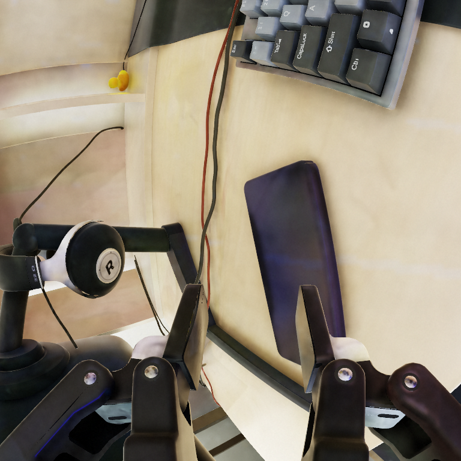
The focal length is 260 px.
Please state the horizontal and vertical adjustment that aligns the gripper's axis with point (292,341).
In the gripper's own frame, pointing the fingers straight at point (292,341) calls for a shift of 3.4 centimeters to the right and 12.0 centimeters down.
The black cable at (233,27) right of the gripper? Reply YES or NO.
NO
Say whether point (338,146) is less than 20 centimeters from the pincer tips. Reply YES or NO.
YES
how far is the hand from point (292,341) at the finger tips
The distance separating point (292,341) from the fingertips is 14.4 centimeters.
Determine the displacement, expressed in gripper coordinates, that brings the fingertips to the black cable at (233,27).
Using the gripper's own axes, the move from the fingertips to the black cable at (233,27) is 2.2 centimeters to the left, 16.1 centimeters up and 19.3 centimeters forward.
